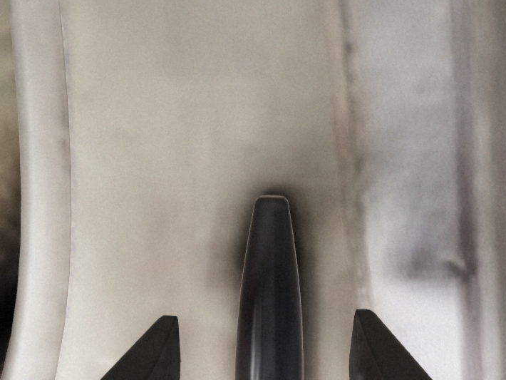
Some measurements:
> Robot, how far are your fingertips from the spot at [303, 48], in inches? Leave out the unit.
2.2
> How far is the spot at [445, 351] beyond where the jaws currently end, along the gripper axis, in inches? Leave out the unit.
0.3
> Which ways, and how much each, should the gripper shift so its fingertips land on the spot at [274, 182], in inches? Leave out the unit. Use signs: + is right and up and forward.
0.1, 0.8, 0.8
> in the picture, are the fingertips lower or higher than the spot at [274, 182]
lower
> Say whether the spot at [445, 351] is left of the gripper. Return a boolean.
false
